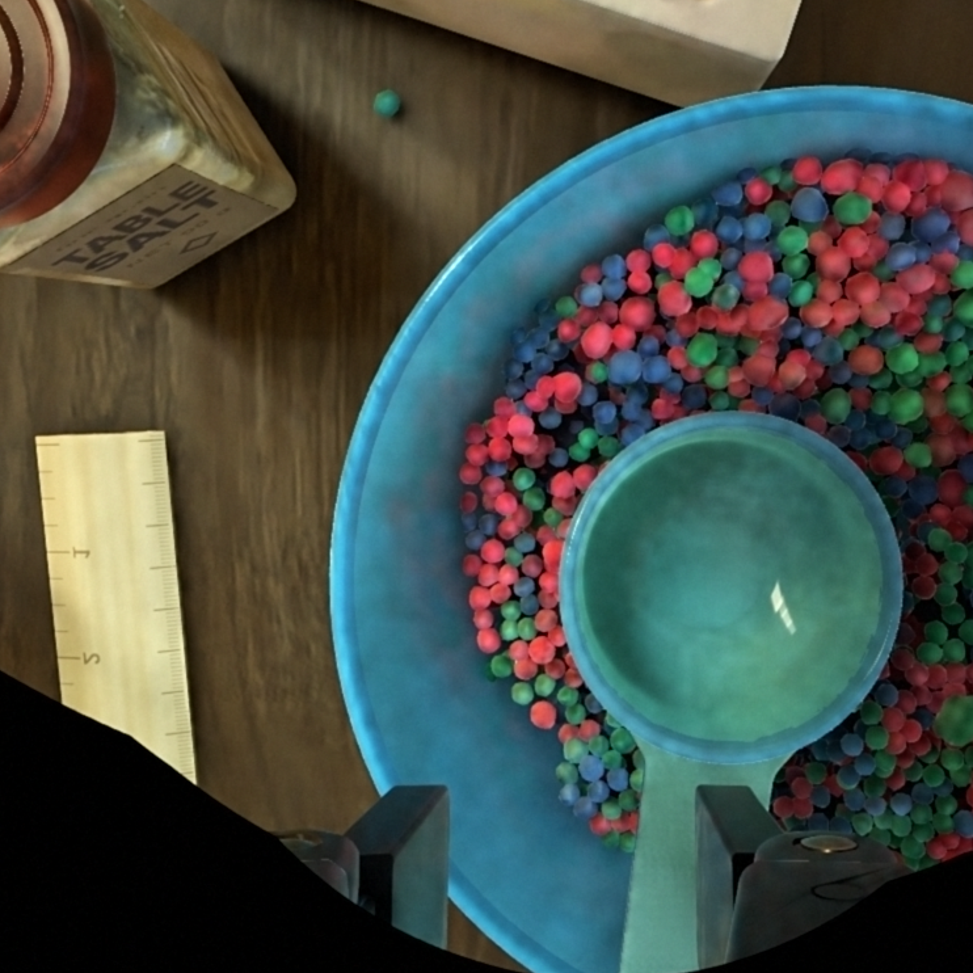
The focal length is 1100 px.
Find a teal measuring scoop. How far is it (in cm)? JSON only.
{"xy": [711, 557], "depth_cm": 22.3}
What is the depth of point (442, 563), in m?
0.223
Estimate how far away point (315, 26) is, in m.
0.251
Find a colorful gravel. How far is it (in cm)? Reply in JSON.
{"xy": [963, 483], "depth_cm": 21.6}
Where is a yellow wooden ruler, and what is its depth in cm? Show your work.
Position in the image: (117, 512)
Opposite edges: (54, 616), (182, 605)
Size in the image = sqrt((182 - 54)^2 + (616 - 605)^2) = 128 px
True size: about 3.1 cm
Distance from the camera = focal length * true size / size in the image = 1100 * 3.1 / 128 = 26.6 cm
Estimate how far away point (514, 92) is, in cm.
25.2
